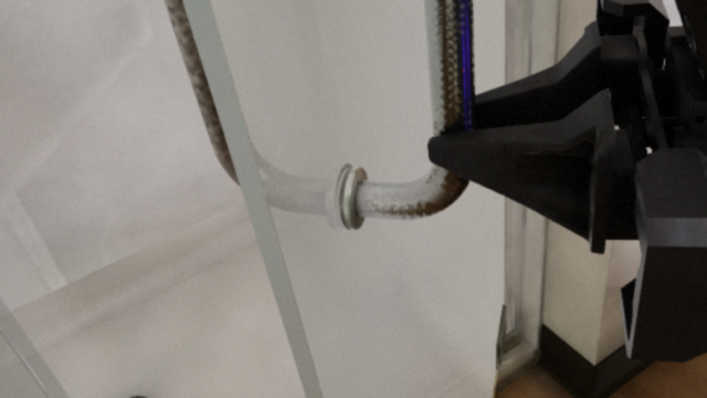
In the real scene, the surface at 685,307 and the surface at 584,64 are separated by 116 millimetres, point to point.
The distance of the surface at 521,71 from the surface at 562,116 is about 757 millimetres.
The surface at 584,64 is more remote from the camera than the surface at 692,186 by 80 millimetres.
Measured point to point, the surface at 702,37 and the surface at 513,227 are 1030 millimetres apart.
Comparing the surface at 702,37 and the surface at 513,227, the smaller distance from the camera belongs to the surface at 702,37.
Of the two, the surface at 562,116 and the surface at 685,307, the one nearest the camera is the surface at 685,307.
The estimated depth of the surface at 521,71 from the camera is 1007 millimetres.
